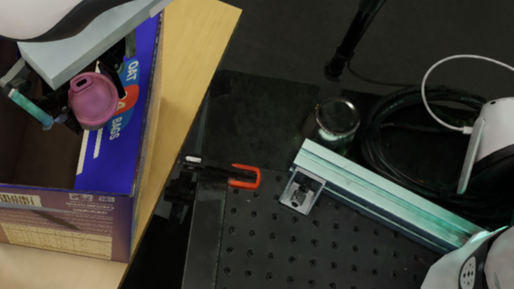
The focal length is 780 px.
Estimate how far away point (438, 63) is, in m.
1.084
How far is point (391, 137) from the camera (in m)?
1.029
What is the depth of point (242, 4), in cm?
197.6
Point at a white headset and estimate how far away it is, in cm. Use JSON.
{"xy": [495, 160], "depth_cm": 94.3}
